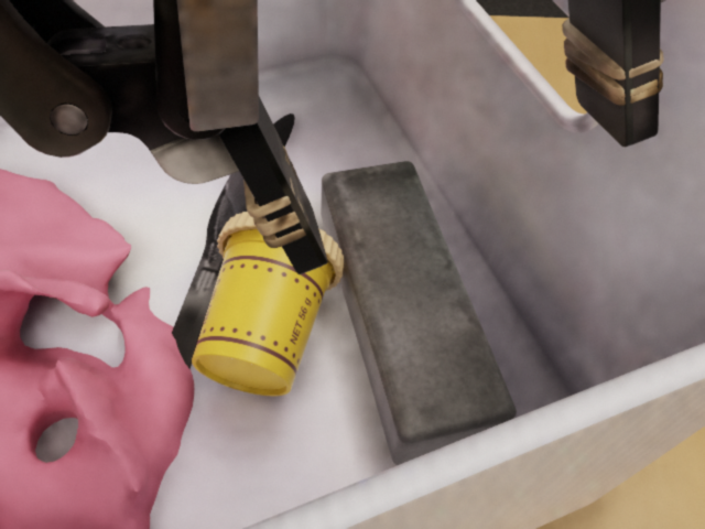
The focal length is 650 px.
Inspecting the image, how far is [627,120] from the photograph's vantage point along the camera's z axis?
125mm

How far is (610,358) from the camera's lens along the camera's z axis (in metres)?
0.223

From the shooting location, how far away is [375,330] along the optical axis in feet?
0.776

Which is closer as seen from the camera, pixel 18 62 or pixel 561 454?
pixel 18 62

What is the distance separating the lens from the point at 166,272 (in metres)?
0.283

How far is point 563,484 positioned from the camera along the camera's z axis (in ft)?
0.497

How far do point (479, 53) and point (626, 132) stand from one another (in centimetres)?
13.8

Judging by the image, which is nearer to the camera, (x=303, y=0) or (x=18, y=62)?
(x=18, y=62)

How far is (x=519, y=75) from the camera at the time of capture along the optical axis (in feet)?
0.761

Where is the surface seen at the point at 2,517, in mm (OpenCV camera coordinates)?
(-115, 83, 213)

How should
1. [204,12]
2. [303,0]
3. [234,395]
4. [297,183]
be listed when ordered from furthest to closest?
1. [303,0]
2. [234,395]
3. [297,183]
4. [204,12]

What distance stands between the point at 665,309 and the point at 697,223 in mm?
31

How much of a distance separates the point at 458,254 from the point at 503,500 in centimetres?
17.0

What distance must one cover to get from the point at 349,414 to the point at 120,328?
100 millimetres

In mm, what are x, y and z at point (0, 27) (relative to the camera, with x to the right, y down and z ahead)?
(-48, -32, 89)

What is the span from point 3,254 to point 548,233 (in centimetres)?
20.3

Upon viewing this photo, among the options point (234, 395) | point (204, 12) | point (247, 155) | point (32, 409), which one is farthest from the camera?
point (234, 395)

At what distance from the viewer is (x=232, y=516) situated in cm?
22.4

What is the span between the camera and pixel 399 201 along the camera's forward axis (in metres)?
0.274

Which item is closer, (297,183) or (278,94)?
(297,183)

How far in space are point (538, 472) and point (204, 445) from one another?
0.151m

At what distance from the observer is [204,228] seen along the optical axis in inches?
11.76

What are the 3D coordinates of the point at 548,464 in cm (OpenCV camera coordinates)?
(3.5, 3.6, 11.7)
